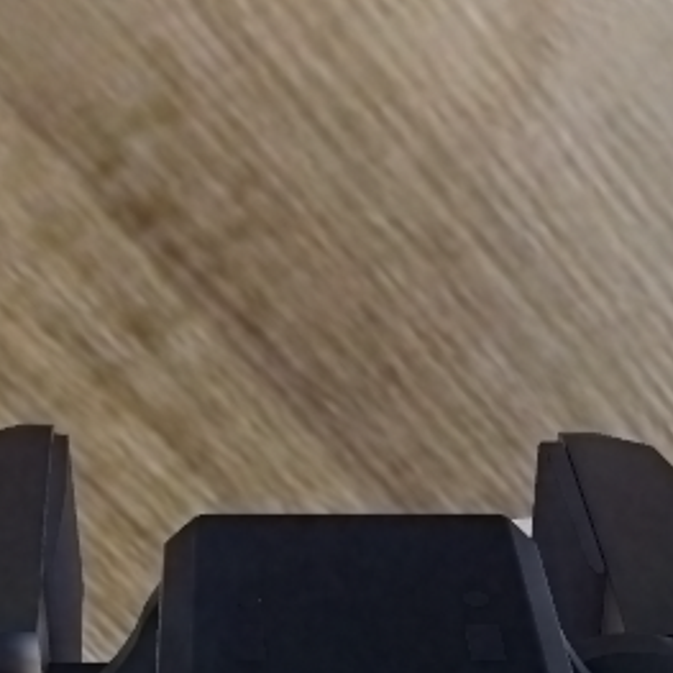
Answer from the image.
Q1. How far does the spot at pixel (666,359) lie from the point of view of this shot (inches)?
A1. The depth is 14.5 inches.

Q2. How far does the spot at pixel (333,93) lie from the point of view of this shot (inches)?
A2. The depth is 13.5 inches.

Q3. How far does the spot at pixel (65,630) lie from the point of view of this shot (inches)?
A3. The depth is 7.3 inches.

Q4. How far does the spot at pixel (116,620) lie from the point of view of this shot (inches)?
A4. The depth is 15.1 inches.

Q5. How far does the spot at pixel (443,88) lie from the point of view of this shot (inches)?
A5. The depth is 13.5 inches.

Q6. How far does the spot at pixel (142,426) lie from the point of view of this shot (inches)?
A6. The depth is 14.4 inches.

